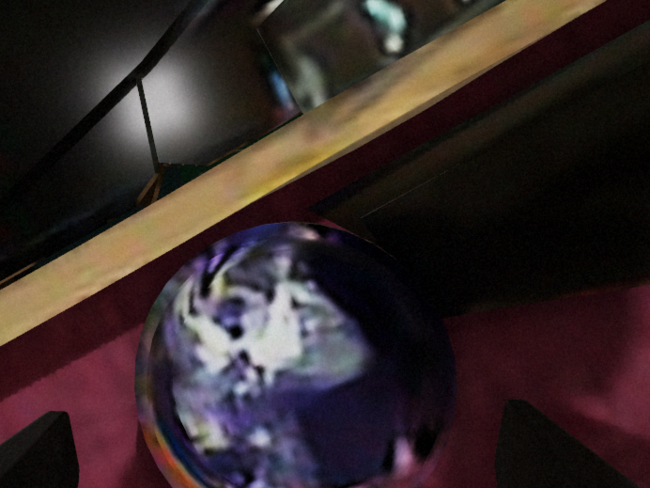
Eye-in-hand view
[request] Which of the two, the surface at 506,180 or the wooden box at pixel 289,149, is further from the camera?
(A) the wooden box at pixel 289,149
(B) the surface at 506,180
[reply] (B) the surface at 506,180
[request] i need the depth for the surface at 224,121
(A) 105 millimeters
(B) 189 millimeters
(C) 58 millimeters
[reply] (A) 105 millimeters
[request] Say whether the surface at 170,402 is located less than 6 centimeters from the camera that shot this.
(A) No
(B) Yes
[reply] (A) No
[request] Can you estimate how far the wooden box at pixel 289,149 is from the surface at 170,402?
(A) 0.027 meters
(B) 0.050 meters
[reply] (B) 0.050 meters
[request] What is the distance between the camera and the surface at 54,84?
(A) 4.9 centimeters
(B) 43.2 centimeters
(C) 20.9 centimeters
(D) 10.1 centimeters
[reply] (D) 10.1 centimeters
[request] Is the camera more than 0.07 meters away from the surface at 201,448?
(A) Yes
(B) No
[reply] (A) Yes
